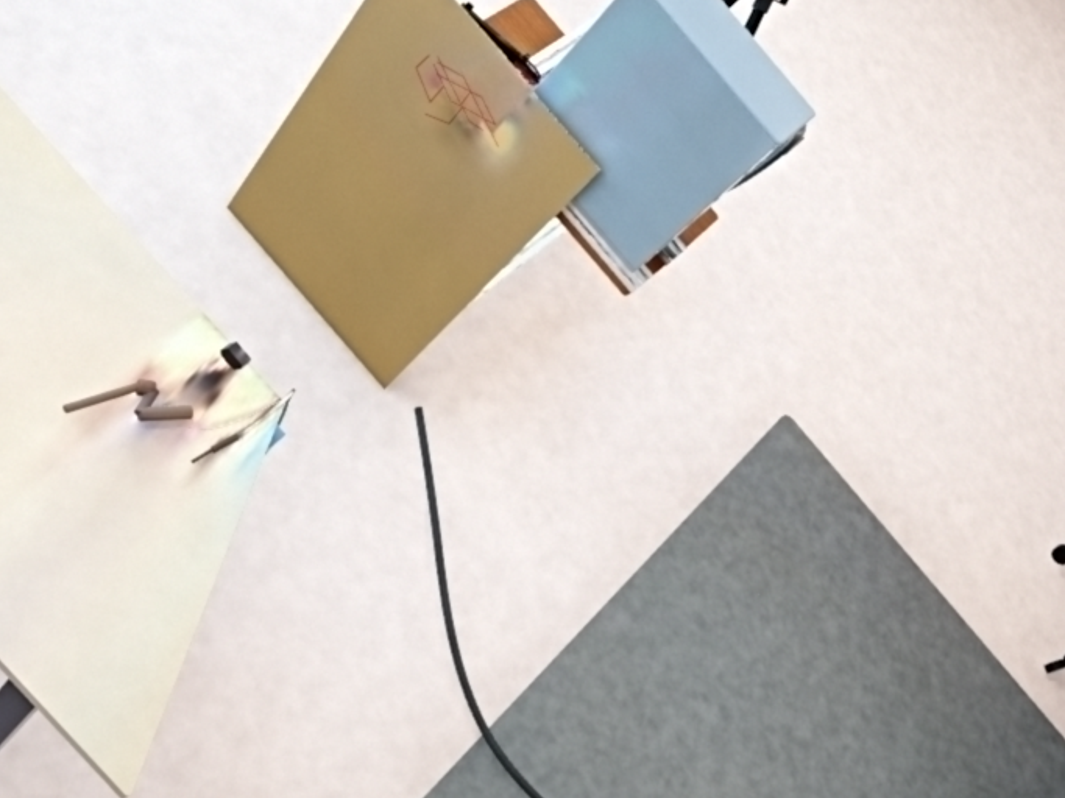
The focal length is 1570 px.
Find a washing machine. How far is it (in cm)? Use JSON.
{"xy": [680, 88], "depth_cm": 262.7}
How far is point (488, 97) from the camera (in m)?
2.846
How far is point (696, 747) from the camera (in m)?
3.532
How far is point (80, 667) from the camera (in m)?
2.150
